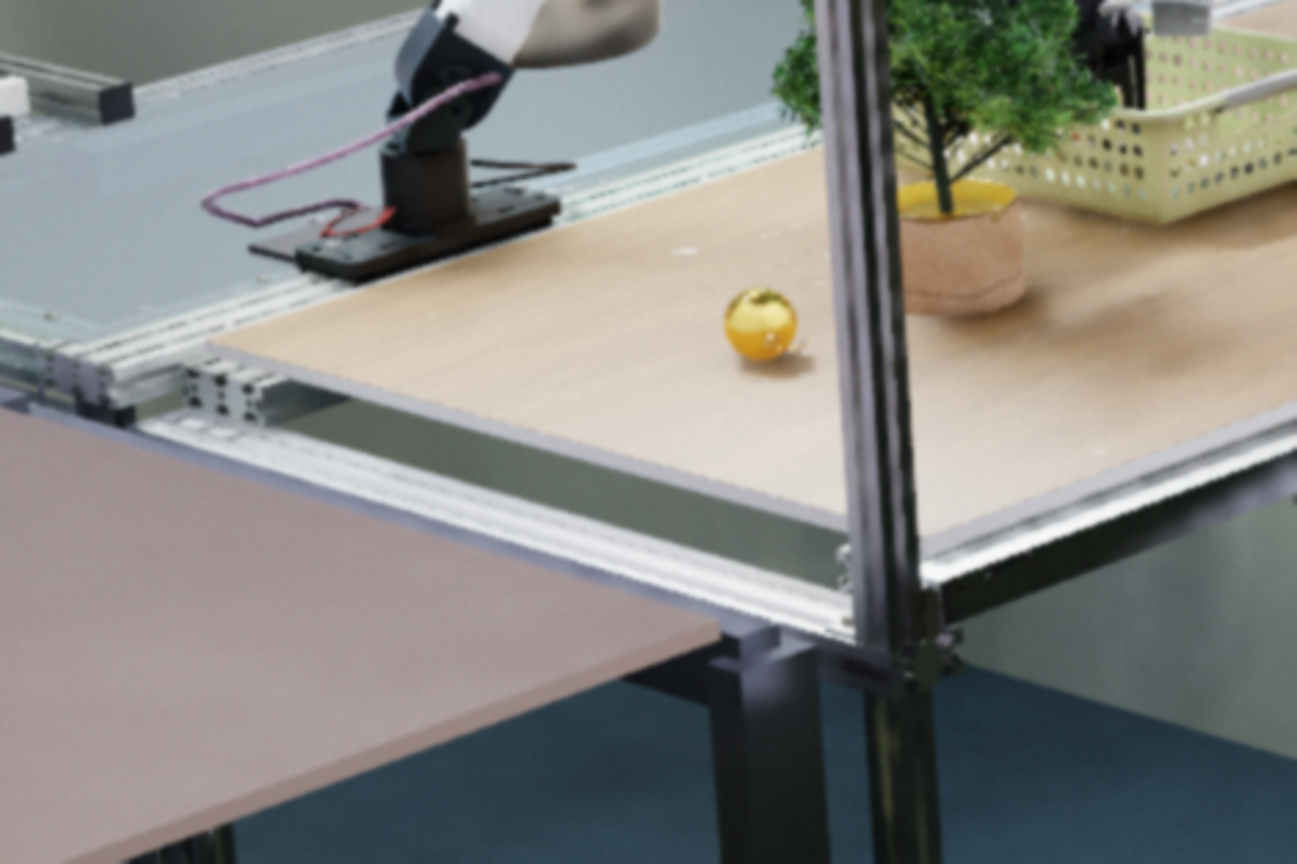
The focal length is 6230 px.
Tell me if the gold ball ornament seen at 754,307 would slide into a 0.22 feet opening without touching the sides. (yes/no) Yes
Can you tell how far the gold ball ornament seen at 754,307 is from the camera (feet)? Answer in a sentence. Relative to the camera, the gold ball ornament seen at 754,307 sits at a depth of 13.3 feet.
